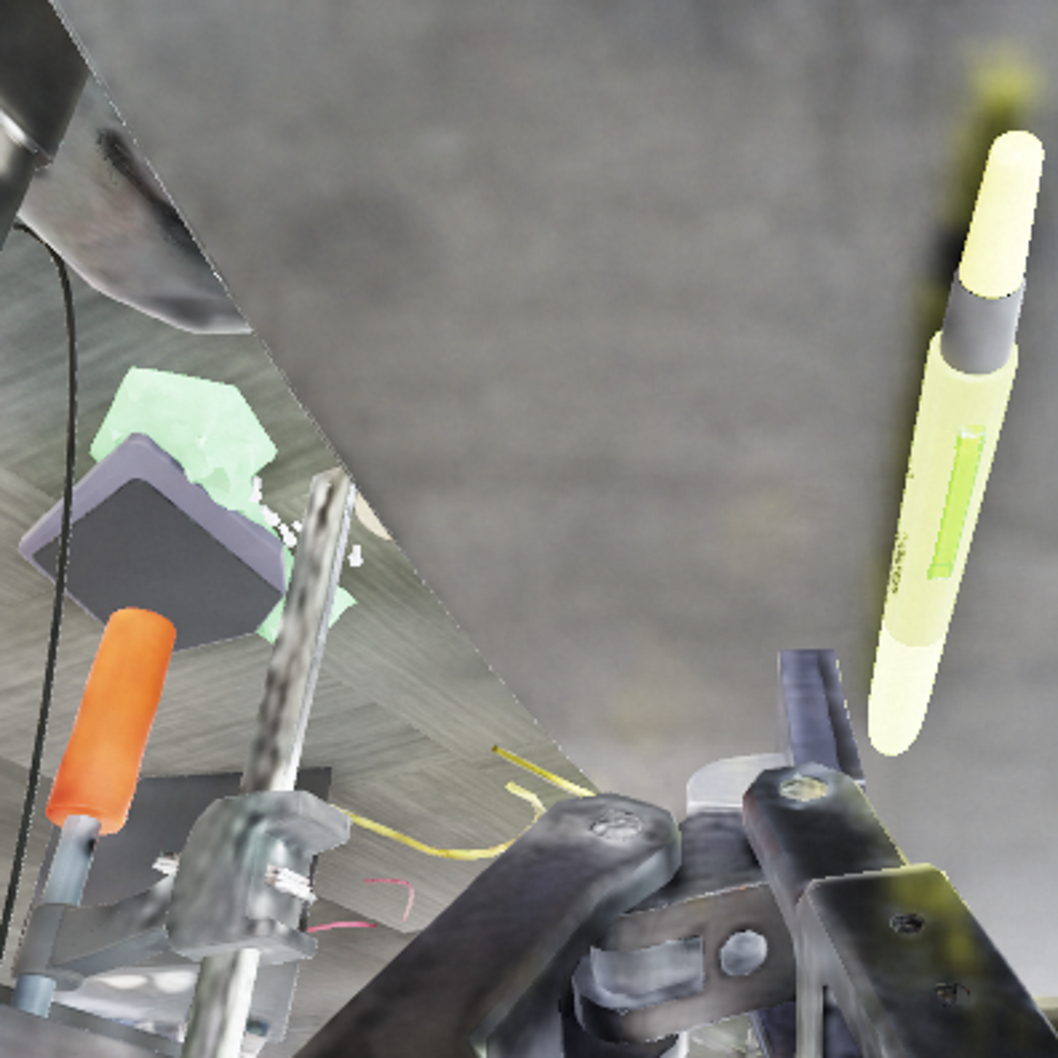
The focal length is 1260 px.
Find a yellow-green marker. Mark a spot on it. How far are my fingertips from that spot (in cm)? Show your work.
Where the fingertips would meet: at (951, 709), depth ≈ 17.2 cm
Yellow-green marker: at (971, 418), depth ≈ 18.3 cm
Ahead = object depth − fingertip depth = 18.3 − 17.2 = 1.1 cm
Right of the fingertips ≈ 0.5 cm
Down from the fingertips ≈ -4.2 cm
Total distance = √(ahead² + right² + down²) = √(1.1² + 0.5² + (-4.2)²) = 4.4 cm
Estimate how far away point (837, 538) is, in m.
0.23
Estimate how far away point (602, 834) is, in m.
0.12
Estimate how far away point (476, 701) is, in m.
1.75
